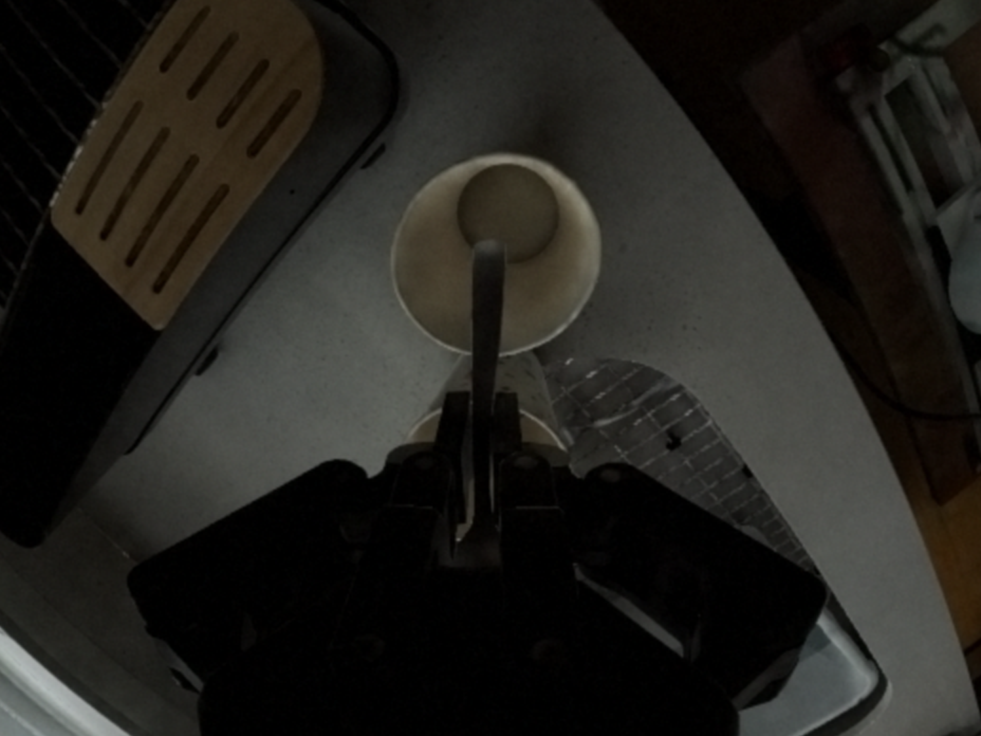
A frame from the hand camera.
Fingers closer to the slotted wooden block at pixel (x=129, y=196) or the black container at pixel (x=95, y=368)?
A) the slotted wooden block
B) the black container
A
